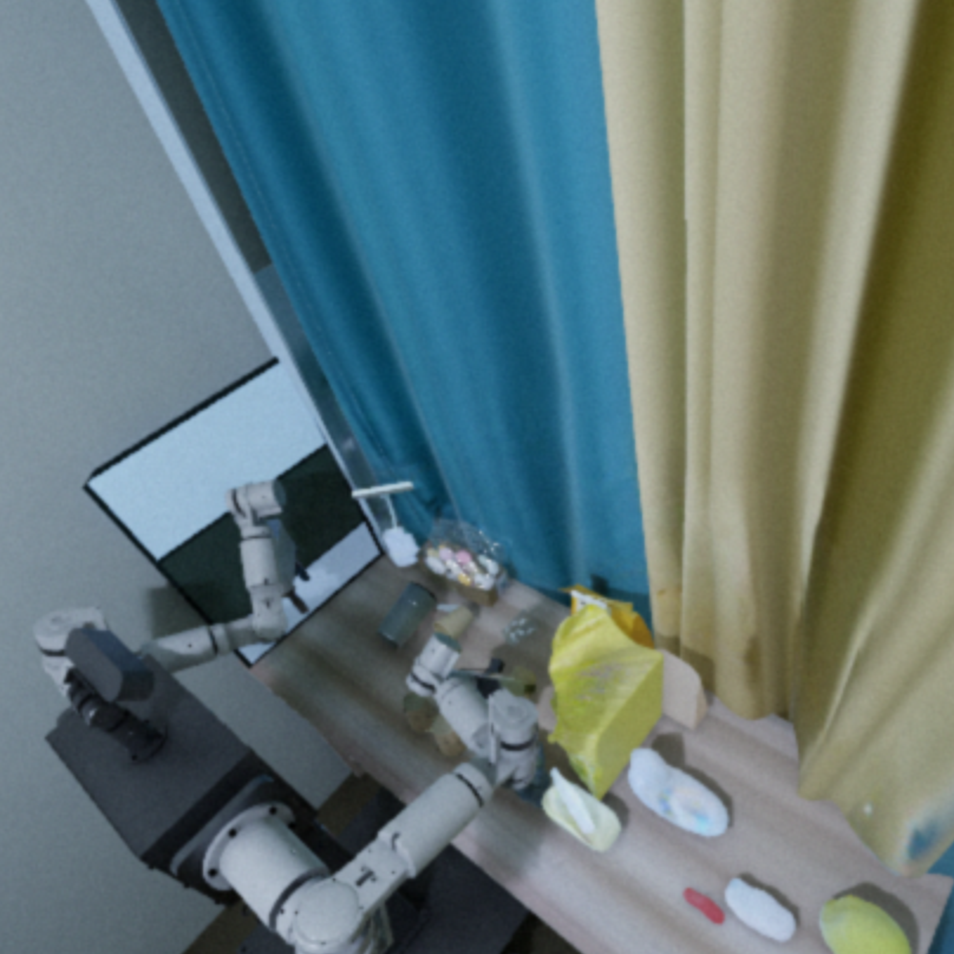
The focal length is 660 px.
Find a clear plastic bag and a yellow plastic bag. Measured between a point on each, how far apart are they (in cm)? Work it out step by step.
Clear plastic bag: at (466, 556), depth ≈ 170.4 cm
Yellow plastic bag: at (603, 669), depth ≈ 130.1 cm
Difference in the image plane ≈ 39.1 cm
Depth difference = 170.4 - 130.1 = 40.3 cm
Total distance = √(difference in the image plane² + depth difference²) = √(39.1² + 40.3²) = 56.2 cm
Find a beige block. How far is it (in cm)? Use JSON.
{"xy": [690, 709], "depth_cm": 137.5}
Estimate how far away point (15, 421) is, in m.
1.181
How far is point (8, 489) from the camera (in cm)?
121.1
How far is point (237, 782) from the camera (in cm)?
91.8
